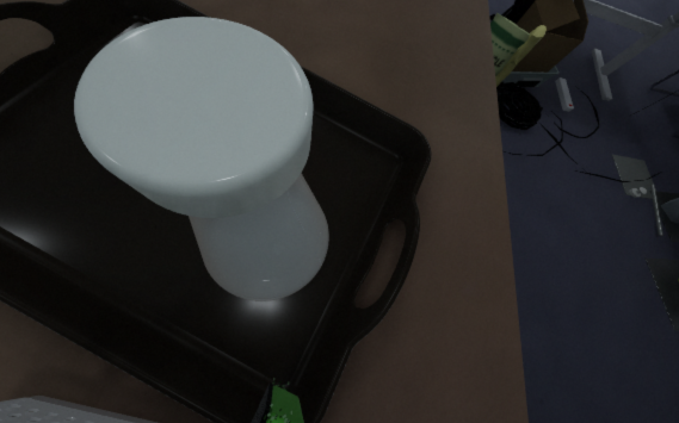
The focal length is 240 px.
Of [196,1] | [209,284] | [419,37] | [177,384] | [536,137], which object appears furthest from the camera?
[536,137]

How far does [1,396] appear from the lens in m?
0.153

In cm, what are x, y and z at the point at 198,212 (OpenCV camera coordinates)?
(-3.6, 0.0, 6.0)

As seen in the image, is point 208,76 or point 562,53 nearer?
point 208,76

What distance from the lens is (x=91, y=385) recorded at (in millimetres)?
163

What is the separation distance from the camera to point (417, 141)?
25.3 cm

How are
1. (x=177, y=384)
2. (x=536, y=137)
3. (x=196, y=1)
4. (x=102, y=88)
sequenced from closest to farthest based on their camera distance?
(x=102, y=88), (x=177, y=384), (x=196, y=1), (x=536, y=137)

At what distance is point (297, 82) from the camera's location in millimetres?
63

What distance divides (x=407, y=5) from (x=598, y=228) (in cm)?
181.1

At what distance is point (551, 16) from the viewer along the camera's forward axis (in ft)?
4.679

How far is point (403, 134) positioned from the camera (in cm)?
25.6

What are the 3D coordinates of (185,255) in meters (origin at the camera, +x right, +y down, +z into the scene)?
(-0.131, 0.037, 0.197)

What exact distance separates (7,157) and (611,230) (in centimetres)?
226.3

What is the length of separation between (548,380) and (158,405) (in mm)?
1540

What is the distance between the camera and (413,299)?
22.5cm

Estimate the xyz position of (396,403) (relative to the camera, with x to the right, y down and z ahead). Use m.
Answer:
(0.046, 0.156, 0.195)

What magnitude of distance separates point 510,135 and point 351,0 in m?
1.622

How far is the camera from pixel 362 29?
0.334m

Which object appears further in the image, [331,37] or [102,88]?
[331,37]

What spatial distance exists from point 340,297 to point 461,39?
41.2 cm

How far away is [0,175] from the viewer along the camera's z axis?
191 mm

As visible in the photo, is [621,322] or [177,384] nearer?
[177,384]

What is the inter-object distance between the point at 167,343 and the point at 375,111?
0.890 ft
